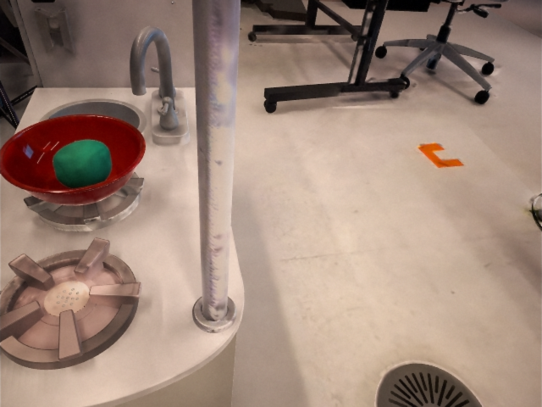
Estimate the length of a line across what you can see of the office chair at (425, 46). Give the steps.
Real size ~ 49.1 cm
Edge pixels: (384, 42), (482, 53)
Size in the image = sqrt((482 - 384)**2 + (53 - 42)**2) = 99 px
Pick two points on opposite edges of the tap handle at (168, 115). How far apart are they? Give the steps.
Real size ~ 5.2 cm
Edge pixels: (168, 96), (168, 130)
Size in the image = 130 - 96 = 34 px
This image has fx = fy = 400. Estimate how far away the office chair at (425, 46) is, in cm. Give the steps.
Depth = focal length * real size / size in the image = 400 * 49.1 / 99 = 198.4 cm
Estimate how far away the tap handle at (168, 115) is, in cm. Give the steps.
Depth = focal length * real size / size in the image = 400 * 5.2 / 34 = 61.2 cm
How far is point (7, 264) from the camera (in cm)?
42.9
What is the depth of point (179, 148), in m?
0.62
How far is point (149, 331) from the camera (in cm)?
38.9
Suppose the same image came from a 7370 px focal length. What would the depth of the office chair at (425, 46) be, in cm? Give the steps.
Depth = focal length * real size / size in the image = 7370 * 49.1 / 99 = 3655.2 cm
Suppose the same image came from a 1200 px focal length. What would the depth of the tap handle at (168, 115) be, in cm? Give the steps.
Depth = focal length * real size / size in the image = 1200 * 5.2 / 34 = 183.5 cm
